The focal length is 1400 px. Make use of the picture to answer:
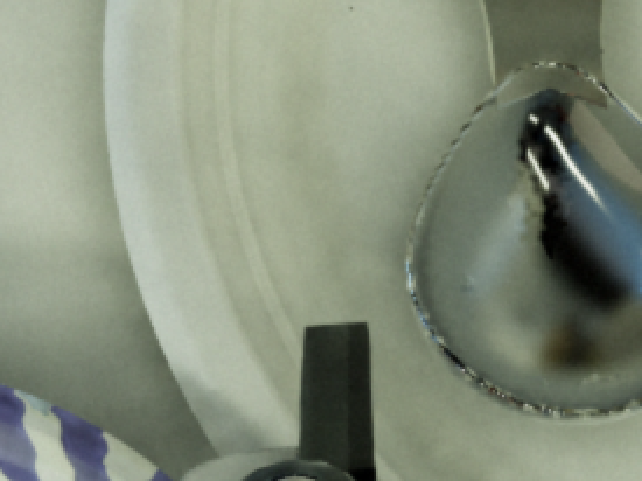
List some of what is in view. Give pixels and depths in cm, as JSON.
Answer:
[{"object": "metal scoop", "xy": [580, 265], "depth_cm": 22.3}]

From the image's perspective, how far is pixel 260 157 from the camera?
0.730ft

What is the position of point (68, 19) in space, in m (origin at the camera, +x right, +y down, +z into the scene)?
(-0.042, -0.037, 0.239)

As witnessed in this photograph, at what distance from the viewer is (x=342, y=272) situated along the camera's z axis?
0.745 ft

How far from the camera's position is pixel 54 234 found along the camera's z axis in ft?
0.76

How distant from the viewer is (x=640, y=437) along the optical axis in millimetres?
222

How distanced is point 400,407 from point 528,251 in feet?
0.11

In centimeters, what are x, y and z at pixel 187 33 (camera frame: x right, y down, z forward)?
(-2.0, -3.2, 21.6)

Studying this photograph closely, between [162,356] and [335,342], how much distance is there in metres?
0.08

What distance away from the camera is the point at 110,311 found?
9.06 inches

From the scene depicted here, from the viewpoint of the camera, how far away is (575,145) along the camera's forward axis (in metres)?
0.23

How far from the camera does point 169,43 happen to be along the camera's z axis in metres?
0.21

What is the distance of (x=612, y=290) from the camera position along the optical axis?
22.0cm
